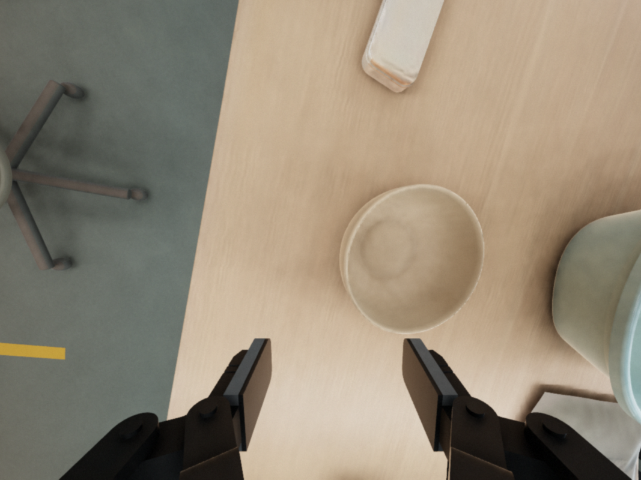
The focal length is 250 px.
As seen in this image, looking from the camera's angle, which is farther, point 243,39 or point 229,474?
point 243,39

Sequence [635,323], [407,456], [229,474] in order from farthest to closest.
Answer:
[407,456]
[635,323]
[229,474]

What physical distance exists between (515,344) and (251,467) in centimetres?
28.6

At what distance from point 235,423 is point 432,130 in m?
0.224

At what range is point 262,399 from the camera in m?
0.106

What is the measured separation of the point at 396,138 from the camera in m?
0.195

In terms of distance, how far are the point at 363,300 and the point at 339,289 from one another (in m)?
0.031

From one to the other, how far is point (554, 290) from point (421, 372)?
25.0 centimetres

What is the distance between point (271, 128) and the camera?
0.178 m

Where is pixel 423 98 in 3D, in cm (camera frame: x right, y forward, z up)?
(8.2, 19.4, 11.2)

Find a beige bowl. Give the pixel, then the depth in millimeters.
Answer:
(400, 278), 206 millimeters

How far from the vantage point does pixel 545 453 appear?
6.2cm

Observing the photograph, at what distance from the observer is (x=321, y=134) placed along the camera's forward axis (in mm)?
185

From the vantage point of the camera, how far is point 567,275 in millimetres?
230

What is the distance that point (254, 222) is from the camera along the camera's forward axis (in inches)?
7.39

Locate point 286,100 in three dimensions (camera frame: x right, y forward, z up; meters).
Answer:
(-0.023, 0.177, 0.099)

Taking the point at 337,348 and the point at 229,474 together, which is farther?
the point at 337,348

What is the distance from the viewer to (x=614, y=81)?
222mm
